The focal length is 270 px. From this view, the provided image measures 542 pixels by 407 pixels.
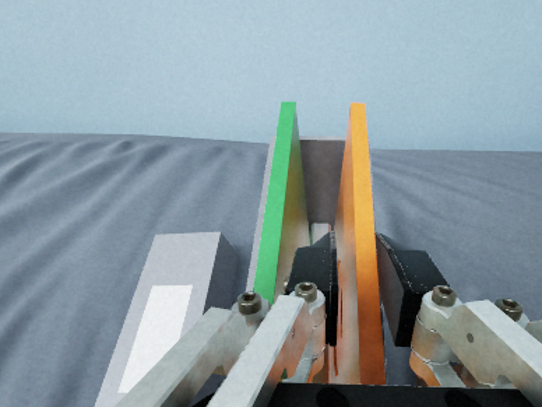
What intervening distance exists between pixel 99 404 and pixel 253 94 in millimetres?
443

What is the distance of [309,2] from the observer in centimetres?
39.6

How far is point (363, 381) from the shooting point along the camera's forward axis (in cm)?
7.1

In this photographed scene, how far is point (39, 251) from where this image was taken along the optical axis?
0.42 meters

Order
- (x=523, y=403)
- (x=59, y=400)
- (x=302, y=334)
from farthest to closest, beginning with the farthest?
1. (x=59, y=400)
2. (x=302, y=334)
3. (x=523, y=403)

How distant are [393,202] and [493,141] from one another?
0.26m

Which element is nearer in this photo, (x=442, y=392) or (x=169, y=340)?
(x=442, y=392)

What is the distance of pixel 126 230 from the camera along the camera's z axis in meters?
0.42

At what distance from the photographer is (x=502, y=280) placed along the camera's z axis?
0.25 meters

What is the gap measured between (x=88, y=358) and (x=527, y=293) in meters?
0.49

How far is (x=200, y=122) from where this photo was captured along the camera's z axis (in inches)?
22.19

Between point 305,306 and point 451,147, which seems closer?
point 305,306

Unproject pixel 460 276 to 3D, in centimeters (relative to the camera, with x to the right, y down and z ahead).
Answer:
(22.4, 8.6, 26.8)

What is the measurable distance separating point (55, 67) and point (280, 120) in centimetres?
55.1

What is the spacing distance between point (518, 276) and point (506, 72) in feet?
0.96

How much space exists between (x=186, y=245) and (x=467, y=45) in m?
0.44

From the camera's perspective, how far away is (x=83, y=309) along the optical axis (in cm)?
35.1

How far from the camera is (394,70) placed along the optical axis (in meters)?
0.41

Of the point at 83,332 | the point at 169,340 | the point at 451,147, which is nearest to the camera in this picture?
the point at 169,340

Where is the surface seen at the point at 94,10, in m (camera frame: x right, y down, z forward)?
(-0.219, -0.243, 0.485)

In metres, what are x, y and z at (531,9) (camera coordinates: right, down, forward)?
(0.324, -0.231, 0.324)

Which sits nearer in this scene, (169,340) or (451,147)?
(169,340)

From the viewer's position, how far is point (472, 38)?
0.36m
